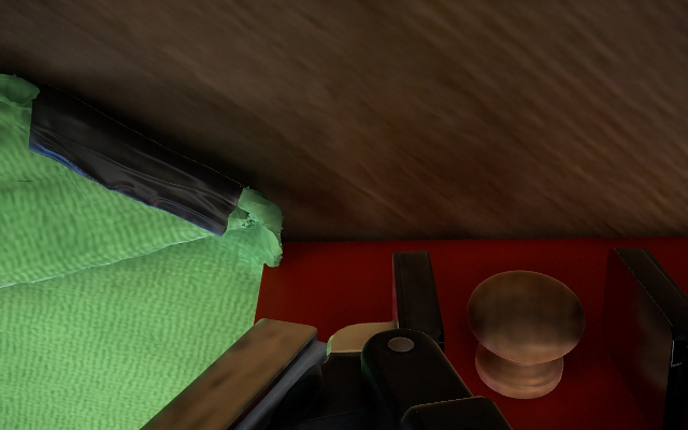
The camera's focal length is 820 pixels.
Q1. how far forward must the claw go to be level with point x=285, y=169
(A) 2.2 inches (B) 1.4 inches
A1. (B) 1.4 inches

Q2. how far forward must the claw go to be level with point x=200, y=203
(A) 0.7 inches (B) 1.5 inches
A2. (A) 0.7 inches

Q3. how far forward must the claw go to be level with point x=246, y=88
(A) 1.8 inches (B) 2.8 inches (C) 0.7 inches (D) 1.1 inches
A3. (D) 1.1 inches

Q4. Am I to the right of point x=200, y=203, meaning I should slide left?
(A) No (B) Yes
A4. (B) Yes

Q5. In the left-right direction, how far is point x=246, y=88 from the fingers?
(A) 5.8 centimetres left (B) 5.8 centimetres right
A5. (A) 5.8 centimetres left

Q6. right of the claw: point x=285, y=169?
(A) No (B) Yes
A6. (A) No

